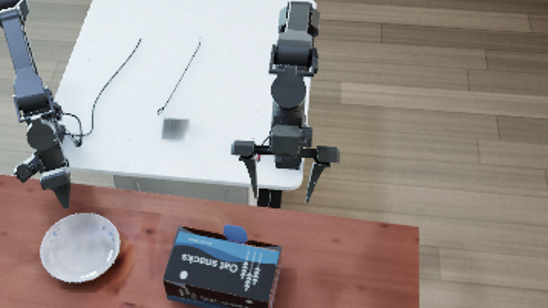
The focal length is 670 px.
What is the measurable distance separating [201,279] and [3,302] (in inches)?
17.52

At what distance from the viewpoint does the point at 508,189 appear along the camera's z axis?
258.3 centimetres

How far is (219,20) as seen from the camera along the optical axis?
6.589ft

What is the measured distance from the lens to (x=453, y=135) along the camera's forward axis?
274.4cm

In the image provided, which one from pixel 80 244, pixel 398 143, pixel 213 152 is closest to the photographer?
pixel 80 244

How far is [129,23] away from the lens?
1992 mm

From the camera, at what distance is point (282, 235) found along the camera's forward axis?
1544mm

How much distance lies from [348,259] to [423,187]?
3.739 ft

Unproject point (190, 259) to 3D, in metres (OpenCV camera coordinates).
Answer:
(-0.174, 0.221, 1.392)

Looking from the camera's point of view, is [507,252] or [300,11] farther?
[507,252]

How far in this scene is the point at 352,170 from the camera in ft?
8.580

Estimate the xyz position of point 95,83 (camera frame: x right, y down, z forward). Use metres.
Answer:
(-0.492, -0.195, 1.831)

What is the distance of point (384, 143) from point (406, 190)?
0.238 meters

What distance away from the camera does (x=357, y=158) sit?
2654 millimetres

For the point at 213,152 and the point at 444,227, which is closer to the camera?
the point at 213,152

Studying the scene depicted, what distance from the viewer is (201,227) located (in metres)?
1.550

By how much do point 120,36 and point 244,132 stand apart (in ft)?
1.719
